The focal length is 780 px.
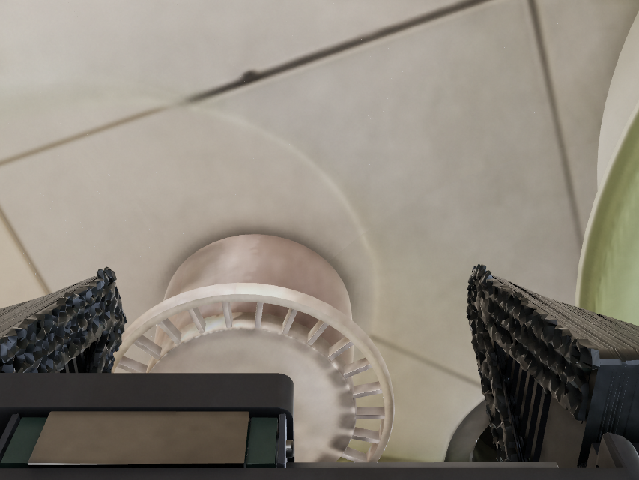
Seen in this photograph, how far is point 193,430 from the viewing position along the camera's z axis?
0.362 feet

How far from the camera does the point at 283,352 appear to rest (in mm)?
368

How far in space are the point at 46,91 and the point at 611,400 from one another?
0.347 m

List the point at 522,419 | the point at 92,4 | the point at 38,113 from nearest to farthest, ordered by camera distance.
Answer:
the point at 522,419
the point at 92,4
the point at 38,113

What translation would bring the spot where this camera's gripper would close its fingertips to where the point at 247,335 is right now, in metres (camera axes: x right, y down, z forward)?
(-0.028, 0.031, 0.160)

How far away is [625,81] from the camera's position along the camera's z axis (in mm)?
306

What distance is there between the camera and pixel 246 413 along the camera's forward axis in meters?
0.114

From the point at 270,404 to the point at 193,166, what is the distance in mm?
319

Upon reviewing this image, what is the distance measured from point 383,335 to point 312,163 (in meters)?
0.123

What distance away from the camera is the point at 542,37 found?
0.391 m

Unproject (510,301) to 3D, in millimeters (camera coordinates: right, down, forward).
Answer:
(41, 13, 168)

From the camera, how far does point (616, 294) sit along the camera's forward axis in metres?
0.252

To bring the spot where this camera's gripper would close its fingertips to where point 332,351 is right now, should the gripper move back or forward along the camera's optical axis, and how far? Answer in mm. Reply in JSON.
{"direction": "forward", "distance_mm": 168}

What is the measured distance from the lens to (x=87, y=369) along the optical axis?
18.4cm

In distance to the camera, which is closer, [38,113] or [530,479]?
[530,479]

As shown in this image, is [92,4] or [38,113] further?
[38,113]

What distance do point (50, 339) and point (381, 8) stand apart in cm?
27.9

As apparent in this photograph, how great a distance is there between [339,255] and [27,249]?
0.587ft

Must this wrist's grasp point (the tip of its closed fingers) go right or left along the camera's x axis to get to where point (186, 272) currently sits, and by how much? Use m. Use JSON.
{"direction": "left", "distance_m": 0.067}

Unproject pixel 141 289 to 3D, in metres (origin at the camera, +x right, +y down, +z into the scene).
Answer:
(-0.105, 0.029, 0.457)

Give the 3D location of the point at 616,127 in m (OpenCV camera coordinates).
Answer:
(0.116, -0.044, 0.304)

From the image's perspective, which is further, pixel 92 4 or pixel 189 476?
pixel 92 4

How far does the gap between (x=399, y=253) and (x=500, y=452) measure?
27.4cm

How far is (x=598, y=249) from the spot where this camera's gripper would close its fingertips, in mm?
107

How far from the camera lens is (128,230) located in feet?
1.439

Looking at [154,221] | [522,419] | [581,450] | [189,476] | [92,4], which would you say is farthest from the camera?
[154,221]

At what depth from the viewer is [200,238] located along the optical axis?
0.442 meters
